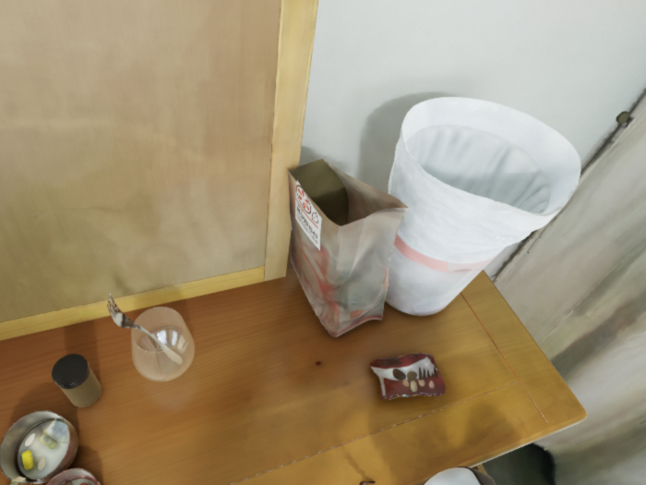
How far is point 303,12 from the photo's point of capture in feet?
1.561

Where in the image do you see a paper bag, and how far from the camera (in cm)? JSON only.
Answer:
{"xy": [333, 259], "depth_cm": 60.5}

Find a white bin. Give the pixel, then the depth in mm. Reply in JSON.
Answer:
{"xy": [515, 187], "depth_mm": 705}

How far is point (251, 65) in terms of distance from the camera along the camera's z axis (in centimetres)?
49.8

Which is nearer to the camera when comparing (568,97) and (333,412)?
(333,412)

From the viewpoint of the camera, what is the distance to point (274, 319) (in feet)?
2.489

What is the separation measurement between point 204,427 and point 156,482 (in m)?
0.090

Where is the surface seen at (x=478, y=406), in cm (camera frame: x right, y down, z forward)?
(24.6, 26.2, 72.3)

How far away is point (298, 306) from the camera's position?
783 millimetres

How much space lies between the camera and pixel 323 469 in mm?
623

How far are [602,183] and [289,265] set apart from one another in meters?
0.850

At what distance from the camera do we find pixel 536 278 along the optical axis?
141.5cm

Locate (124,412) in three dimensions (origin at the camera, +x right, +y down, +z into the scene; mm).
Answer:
(-289, 246, 622)

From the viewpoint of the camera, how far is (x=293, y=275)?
82.3cm

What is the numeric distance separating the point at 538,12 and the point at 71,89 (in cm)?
69.7

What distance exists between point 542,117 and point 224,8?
0.750m

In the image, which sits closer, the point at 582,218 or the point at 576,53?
the point at 576,53

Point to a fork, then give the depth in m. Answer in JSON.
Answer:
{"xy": [124, 321], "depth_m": 0.579}

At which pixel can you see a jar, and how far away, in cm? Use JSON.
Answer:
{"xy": [93, 393], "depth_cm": 60.6}

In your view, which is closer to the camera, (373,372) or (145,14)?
(145,14)

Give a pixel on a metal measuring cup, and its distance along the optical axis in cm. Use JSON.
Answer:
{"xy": [58, 433], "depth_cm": 58.1}

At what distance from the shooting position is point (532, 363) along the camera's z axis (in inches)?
31.12
